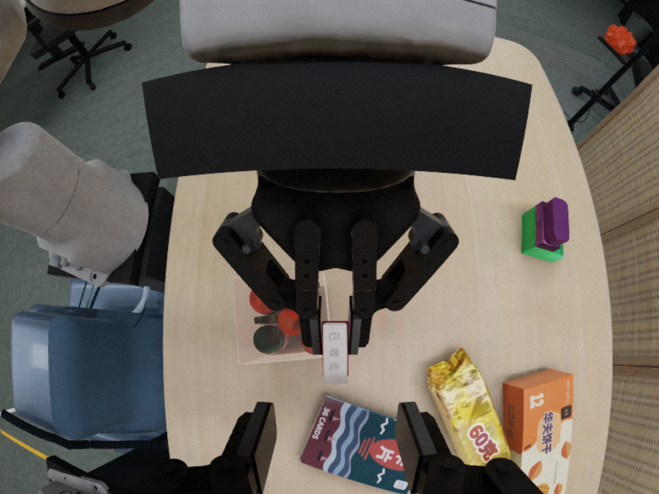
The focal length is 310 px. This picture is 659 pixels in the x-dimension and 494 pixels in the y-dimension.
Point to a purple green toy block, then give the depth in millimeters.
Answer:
(553, 225), 324 millimeters

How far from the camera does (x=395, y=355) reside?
364mm

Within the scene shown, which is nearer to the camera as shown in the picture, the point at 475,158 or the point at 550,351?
the point at 475,158

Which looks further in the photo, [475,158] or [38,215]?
[38,215]

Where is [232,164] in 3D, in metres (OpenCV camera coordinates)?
(-0.023, -0.019, 0.069)

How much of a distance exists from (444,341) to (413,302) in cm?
6.5

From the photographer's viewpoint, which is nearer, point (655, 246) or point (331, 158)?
point (331, 158)

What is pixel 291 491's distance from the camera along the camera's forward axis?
316mm

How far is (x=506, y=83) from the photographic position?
0.06 metres

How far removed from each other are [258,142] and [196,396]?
39.2 cm

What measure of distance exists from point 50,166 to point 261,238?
0.26 metres

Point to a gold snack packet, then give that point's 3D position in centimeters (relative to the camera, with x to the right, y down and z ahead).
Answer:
(461,410), at (15.0, 18.4, 30.1)

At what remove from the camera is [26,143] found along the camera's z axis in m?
0.19

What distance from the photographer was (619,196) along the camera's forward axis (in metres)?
0.81

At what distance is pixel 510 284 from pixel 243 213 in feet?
1.23

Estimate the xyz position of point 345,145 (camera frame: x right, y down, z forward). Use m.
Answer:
(0.003, -0.022, 0.067)

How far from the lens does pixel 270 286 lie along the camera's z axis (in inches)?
6.75

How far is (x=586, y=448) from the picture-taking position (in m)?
0.31

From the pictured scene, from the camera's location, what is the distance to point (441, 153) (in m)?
0.07
